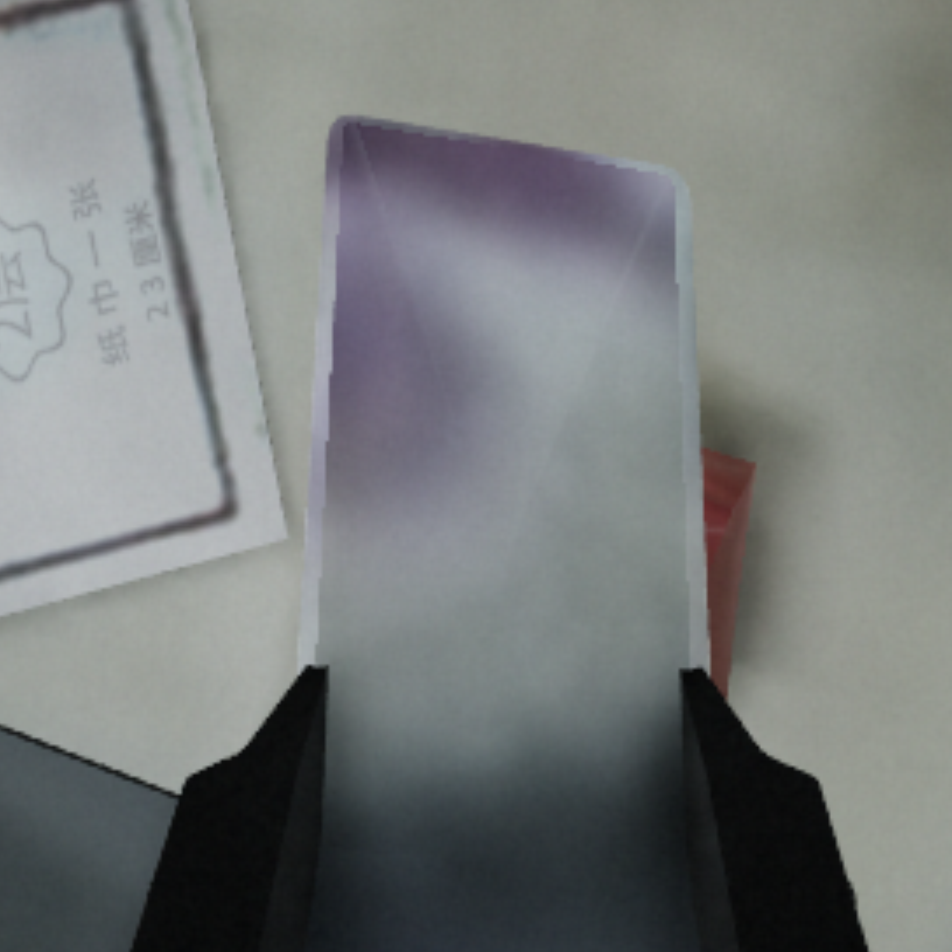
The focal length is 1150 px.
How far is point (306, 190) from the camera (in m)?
0.335
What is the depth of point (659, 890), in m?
0.145
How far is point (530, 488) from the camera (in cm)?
16.0
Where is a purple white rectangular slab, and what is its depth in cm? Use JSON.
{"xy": [575, 523], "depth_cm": 15.8}
